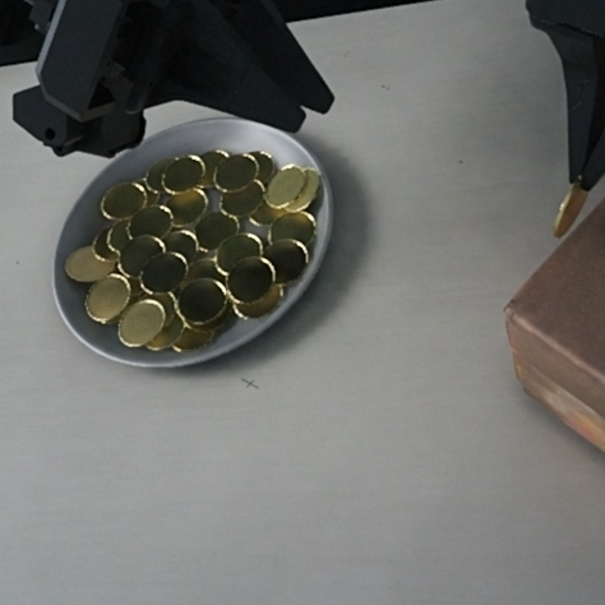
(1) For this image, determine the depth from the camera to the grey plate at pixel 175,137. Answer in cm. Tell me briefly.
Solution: Estimated at 61.0cm.
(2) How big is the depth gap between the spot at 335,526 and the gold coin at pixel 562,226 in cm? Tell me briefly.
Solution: Around 9.4cm deeper.
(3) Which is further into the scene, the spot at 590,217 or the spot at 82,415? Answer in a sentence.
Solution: The farther one is the spot at 82,415.
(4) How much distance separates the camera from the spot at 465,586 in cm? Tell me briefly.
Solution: Close to 41.6cm.
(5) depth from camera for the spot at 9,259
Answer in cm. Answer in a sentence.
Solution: It's about 61.3cm away.
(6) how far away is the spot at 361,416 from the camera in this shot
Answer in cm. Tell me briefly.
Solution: Roughly 47.6cm from the viewpoint.
